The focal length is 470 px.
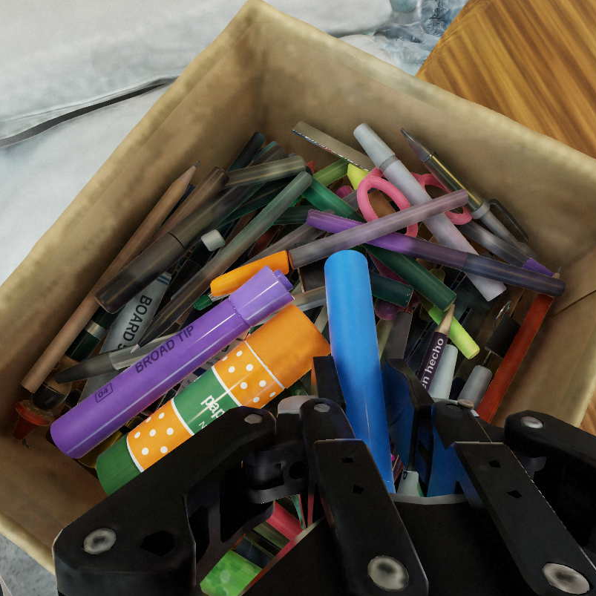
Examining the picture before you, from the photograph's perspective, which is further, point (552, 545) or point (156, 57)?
point (156, 57)

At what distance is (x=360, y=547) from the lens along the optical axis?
0.073 meters

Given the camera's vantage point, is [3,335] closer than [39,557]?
No

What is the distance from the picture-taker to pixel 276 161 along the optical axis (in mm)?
244

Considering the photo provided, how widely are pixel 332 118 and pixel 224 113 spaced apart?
2.30 inches

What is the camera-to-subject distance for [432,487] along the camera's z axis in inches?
4.65

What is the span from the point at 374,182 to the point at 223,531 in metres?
0.178

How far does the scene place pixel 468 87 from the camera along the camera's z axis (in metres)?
0.346

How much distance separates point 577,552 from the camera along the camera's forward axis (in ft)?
0.242

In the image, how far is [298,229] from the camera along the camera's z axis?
0.236m

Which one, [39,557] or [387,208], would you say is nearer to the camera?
[39,557]

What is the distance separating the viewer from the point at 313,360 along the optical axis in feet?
0.534

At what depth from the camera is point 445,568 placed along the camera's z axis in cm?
7.8

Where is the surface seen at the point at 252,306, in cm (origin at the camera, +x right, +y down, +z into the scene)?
(-1.8, 0.4, 19.0)

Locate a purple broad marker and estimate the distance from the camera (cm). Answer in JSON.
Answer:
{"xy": [182, 355], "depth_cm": 19.0}

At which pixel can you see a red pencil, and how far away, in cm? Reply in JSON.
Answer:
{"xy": [533, 321], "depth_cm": 22.8}

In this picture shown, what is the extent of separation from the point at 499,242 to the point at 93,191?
19.5 cm

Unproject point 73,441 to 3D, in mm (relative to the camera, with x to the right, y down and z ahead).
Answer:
(-92, 59, 188)

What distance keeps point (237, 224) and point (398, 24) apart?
0.785 m
